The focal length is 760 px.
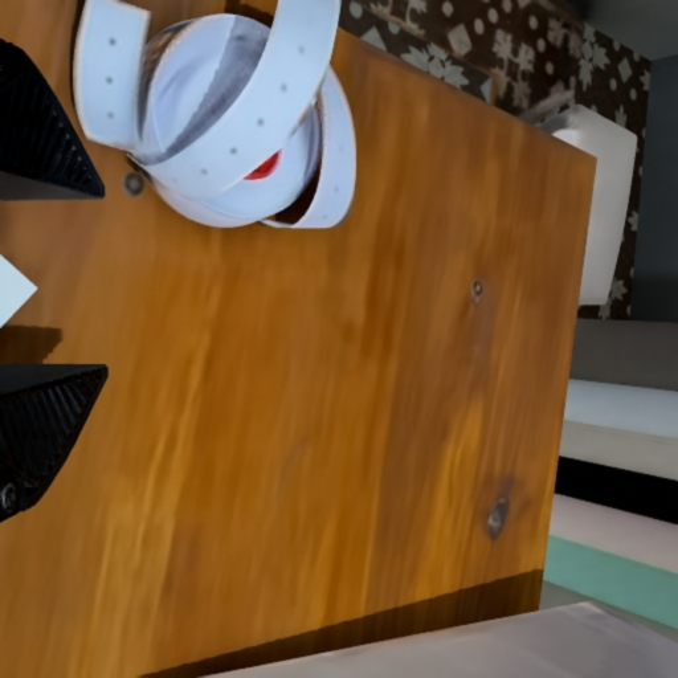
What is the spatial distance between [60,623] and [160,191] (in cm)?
14.7

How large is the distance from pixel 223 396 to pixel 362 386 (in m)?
0.068

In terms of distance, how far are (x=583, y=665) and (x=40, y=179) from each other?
0.876ft

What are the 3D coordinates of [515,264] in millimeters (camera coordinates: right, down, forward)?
(90, -38, 386)

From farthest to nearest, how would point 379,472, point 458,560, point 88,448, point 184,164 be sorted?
point 458,560 > point 379,472 > point 88,448 > point 184,164

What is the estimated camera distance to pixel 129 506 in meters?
0.262

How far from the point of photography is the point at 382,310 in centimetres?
33.1

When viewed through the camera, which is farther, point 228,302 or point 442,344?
point 442,344

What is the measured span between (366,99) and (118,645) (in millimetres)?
231

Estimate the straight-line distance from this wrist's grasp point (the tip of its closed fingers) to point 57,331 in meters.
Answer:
0.056

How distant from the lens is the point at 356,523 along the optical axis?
0.329m

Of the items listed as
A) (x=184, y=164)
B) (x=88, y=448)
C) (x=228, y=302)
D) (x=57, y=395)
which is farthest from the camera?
(x=228, y=302)

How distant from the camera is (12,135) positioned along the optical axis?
146 millimetres

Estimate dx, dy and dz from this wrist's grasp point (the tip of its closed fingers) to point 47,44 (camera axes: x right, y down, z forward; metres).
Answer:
(-0.020, -0.077, 0.044)

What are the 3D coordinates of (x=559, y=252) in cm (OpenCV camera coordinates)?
(11.9, -4.7, 40.9)

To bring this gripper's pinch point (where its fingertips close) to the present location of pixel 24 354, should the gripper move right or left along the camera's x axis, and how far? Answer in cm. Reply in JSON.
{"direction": "left", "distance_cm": 2.7}

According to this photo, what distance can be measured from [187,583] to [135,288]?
110 mm

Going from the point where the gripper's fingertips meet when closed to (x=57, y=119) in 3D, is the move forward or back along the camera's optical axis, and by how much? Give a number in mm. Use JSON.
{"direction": "back", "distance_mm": 29}

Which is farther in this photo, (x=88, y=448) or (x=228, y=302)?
(x=228, y=302)

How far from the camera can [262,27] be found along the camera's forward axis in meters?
0.265

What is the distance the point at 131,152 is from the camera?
0.255 meters

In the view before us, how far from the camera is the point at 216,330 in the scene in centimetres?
28.0

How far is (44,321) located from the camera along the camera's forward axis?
241 mm

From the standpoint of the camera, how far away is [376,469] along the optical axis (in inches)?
13.17

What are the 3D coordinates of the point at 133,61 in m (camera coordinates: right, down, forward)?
(-0.066, -0.089, 0.244)

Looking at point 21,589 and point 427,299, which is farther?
point 427,299

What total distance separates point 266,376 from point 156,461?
5.3 cm
